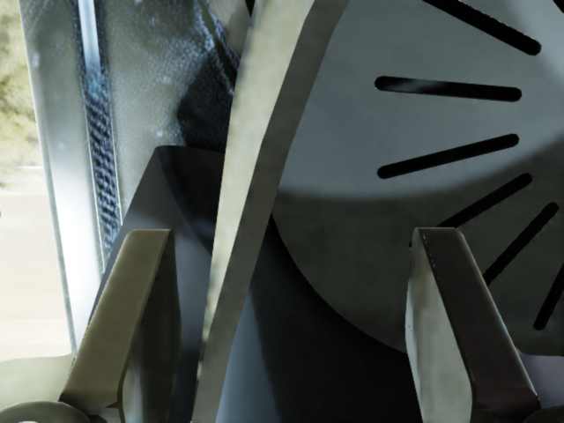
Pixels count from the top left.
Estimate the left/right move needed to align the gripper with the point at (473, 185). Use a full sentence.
The TCP must translate sideways to align with the point at (473, 185), by 2 inches to the right.
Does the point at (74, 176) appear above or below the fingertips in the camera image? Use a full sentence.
In the camera image, the point at (74, 176) is above the fingertips.
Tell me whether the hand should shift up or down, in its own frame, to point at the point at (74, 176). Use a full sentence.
For pointing at the point at (74, 176), the required vertical shift in the gripper frame is down.
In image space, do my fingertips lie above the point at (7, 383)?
Yes.
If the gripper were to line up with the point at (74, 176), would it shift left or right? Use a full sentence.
From the hand's current position, the point at (74, 176) is to the left.
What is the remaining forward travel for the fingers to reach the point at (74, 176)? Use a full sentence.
The fingertips would come level with the point at (74, 176) after a forward move of 4 inches.
